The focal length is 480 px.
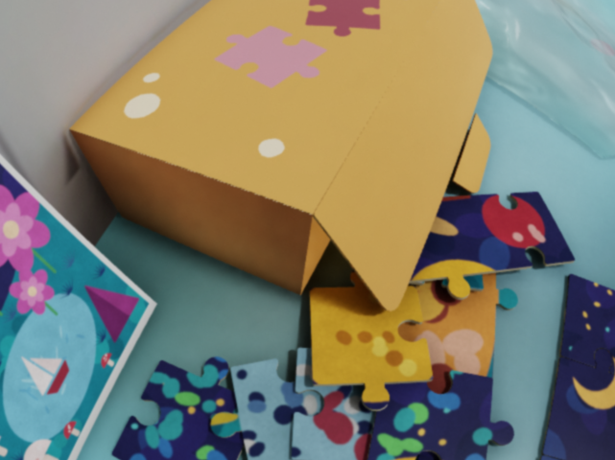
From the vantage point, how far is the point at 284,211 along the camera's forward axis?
15.6 centimetres

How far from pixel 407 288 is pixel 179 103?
122 millimetres

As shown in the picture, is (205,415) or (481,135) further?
(481,135)

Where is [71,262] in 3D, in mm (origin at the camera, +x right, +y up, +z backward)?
(-86, -11, -159)

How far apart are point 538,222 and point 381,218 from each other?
9.7cm

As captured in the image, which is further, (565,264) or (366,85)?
(565,264)

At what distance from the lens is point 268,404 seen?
16.9cm

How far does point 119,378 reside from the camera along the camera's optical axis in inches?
7.01

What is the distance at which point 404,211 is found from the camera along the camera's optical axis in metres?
0.19

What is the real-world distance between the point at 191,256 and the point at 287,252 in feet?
0.19

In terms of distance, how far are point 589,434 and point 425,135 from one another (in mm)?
149

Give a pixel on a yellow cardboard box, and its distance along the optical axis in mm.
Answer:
[231,160], 164 mm

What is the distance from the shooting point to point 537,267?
0.21 m

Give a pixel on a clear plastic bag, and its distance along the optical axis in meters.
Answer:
(565, 62), 0.278 meters

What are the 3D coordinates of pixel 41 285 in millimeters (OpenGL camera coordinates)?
(-93, -18, -148)

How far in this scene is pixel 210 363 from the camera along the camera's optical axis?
0.591 ft

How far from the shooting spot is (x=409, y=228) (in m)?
0.19

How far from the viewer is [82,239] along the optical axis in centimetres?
16.3

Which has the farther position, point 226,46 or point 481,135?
point 481,135
